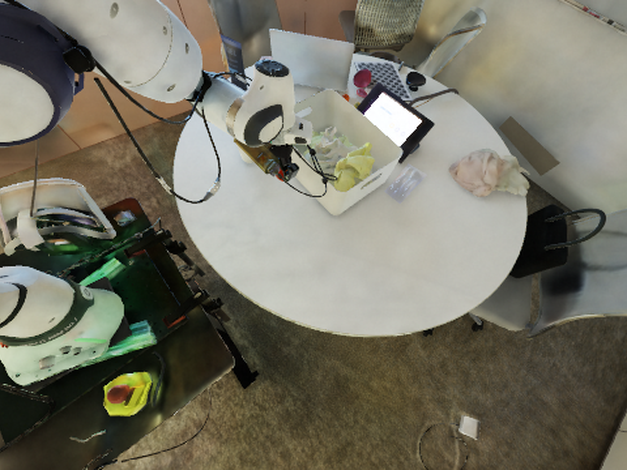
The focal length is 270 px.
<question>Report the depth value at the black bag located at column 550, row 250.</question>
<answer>0.930 metres, roughly.</answer>
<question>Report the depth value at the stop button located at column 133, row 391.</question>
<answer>0.582 metres, roughly.</answer>
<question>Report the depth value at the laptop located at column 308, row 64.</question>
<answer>1.117 metres, roughly.</answer>
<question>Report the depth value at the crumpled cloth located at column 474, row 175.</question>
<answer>0.979 metres, roughly.</answer>
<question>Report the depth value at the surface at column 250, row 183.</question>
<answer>0.962 metres, roughly.</answer>
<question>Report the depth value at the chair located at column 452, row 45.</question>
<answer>1.454 metres, roughly.</answer>
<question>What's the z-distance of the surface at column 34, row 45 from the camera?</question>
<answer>0.224 metres, roughly.</answer>
